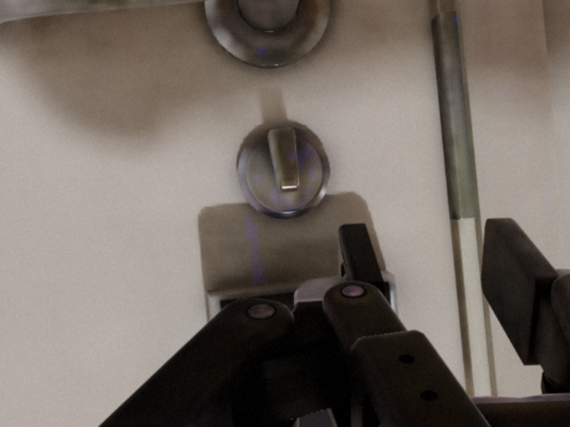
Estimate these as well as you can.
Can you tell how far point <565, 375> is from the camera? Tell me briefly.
That's 12.4 centimetres.
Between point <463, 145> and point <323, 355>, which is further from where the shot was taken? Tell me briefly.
The more distant is point <463, 145>.
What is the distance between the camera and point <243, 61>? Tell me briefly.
Estimated at 26.5 centimetres.
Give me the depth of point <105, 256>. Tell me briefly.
The camera is 26.3 centimetres from point <105, 256>.
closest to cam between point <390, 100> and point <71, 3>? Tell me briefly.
Point <71, 3> is closer to the camera.
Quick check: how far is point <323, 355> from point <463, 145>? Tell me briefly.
Looks like 17.4 centimetres.
